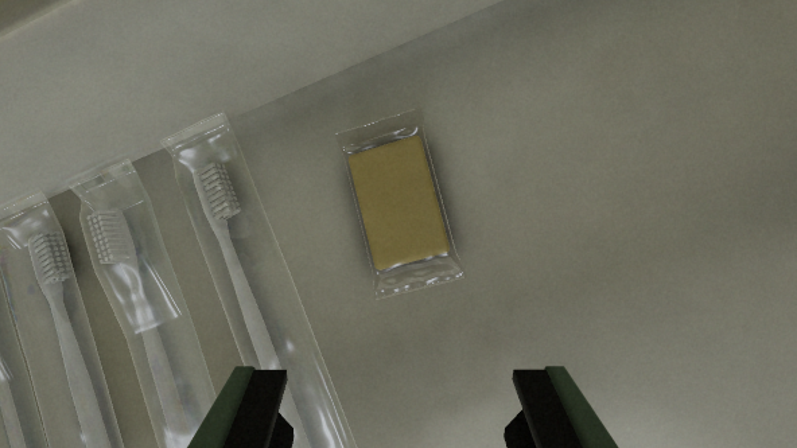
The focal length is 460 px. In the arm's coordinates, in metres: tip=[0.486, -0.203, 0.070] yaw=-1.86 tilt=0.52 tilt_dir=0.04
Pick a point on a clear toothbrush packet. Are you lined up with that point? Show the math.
Clear toothbrush packet: at (62, 349)
Going straight down, the gripper lands at: (430, 337)
Gap right in the picture ≈ -0.177 m
Gap up in the picture ≈ -0.009 m
Picture right, in the arm's axes = (cos(yaw), sin(yaw)) = (cos(-1.86), sin(-1.86)) = (-0.285, -0.958)
Picture up, in the arm's axes = (-sin(yaw), cos(yaw)) = (0.958, -0.285)
Move = gap right × picture right + gap up × picture up = -0.177 × (-0.285, -0.958) + (-0.009) × (0.958, -0.285) = (0.042, 0.172) m
Target = tip + move = (0.486, -0.203) + (0.042, 0.172) = (0.528, -0.031) m
Distance to move = √(0.042² + 0.172²) = 0.177 m
Lined up (within 0.02 m)? 0.177 ≥ 0.02, so no
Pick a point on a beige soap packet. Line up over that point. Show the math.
Beige soap packet: at (413, 222)
Going straight down, the gripper lands at: (430, 337)
Gap right in the picture ≈ -0.007 m
Gap up in the picture ≈ 0.050 m
Picture right, in the arm's axes = (cos(yaw), sin(yaw)) = (cos(-1.86), sin(-1.86)) = (-0.285, -0.958)
Picture up, in the arm's axes = (-sin(yaw), cos(yaw)) = (0.958, -0.285)
Move = gap right × picture right + gap up × picture up = -0.007 × (-0.285, -0.958) + 0.050 × (0.958, -0.285) = (0.050, -0.008) m
Target = tip + move = (0.486, -0.203) + (0.050, -0.008) = (0.536, -0.211) m
Distance to move = √(0.050² + (-0.008)²) = 0.051 m
Lined up before moving (within 0.02 m)? 0.051 ≥ 0.02, so no
